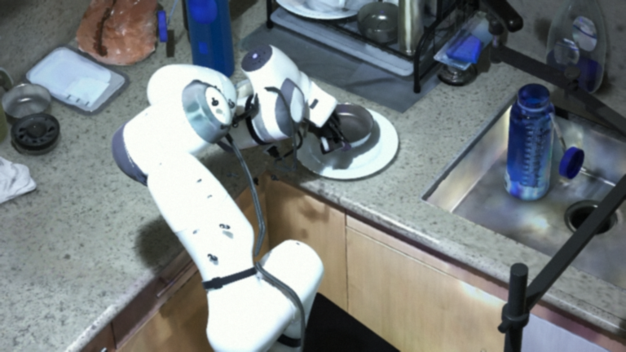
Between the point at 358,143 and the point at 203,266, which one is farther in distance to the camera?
the point at 358,143

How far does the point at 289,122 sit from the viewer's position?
9.758 feet

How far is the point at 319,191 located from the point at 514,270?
31.47 inches

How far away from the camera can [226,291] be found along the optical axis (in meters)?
2.59

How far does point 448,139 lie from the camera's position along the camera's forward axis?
3.36 meters

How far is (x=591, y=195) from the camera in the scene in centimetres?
345.1

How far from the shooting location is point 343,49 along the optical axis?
3.50 meters

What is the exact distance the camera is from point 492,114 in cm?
341.4

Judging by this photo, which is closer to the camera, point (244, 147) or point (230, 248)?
point (230, 248)

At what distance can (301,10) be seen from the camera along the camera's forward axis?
3.54 m

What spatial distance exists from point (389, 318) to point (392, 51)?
0.58 metres

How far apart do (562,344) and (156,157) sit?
0.99 metres

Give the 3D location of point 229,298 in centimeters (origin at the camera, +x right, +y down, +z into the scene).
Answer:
(-13.6, 20.0, 259.1)

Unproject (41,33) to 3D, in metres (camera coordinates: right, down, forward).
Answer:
(-0.603, -0.317, 3.532)

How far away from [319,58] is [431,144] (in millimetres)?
371

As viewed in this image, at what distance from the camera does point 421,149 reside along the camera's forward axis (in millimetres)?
3343

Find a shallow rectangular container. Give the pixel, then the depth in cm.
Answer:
[64,84], 351.2 cm

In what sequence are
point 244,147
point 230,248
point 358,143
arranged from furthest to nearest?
point 358,143 > point 244,147 > point 230,248
